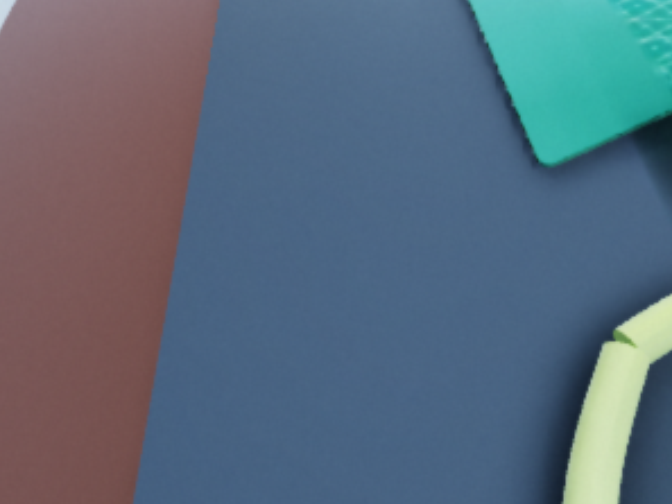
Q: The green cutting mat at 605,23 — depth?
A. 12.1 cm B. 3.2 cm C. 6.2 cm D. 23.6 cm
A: D
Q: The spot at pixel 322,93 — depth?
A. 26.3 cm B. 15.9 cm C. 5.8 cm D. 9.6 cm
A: A
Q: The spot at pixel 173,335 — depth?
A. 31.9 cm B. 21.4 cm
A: B
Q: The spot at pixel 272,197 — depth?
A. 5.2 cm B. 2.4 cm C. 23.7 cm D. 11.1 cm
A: C
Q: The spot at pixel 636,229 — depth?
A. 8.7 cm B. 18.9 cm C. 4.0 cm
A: B
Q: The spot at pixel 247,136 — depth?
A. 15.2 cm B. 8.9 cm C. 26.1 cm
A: C
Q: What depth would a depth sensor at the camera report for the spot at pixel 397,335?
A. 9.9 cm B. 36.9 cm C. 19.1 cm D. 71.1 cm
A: C
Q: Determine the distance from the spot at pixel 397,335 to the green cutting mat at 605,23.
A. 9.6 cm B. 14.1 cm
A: B
